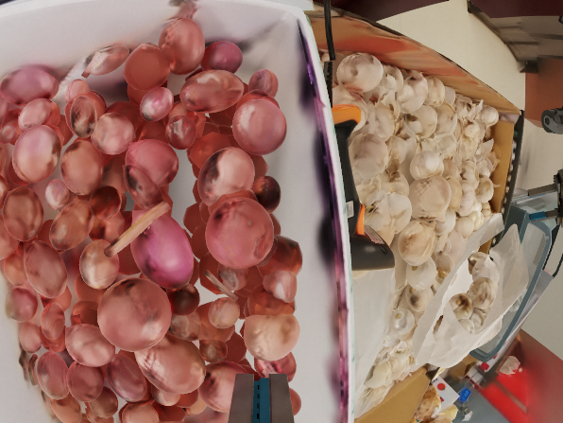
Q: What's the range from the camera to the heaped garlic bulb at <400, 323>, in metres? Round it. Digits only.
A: 0.39
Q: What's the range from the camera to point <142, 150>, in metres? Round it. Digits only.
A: 0.15
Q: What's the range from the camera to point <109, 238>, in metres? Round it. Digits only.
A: 0.17
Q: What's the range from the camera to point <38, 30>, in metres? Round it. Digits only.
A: 0.09
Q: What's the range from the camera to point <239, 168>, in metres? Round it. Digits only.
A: 0.15
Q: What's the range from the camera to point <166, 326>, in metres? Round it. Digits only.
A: 0.14
